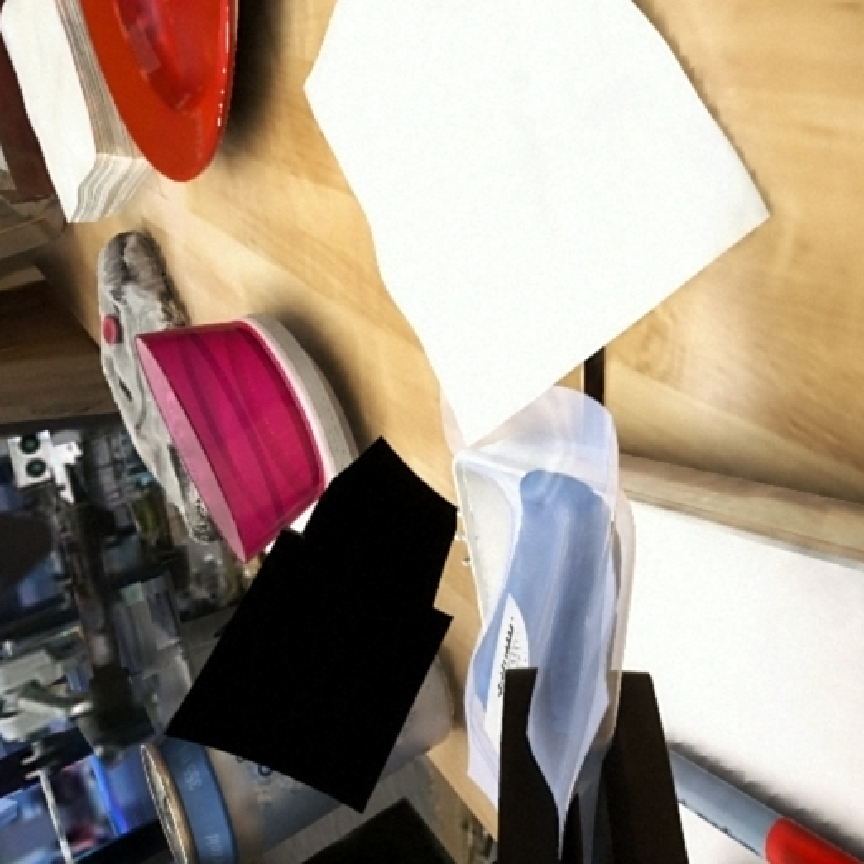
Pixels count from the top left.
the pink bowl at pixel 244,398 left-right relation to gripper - left
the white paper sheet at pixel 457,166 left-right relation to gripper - left
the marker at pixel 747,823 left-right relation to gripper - right
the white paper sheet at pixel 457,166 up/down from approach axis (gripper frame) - up by 2 centimeters
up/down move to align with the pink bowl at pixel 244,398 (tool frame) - down by 9 centimeters
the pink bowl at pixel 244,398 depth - 37 centimeters
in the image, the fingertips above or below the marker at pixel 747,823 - above
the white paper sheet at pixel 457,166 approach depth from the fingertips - 20 centimeters
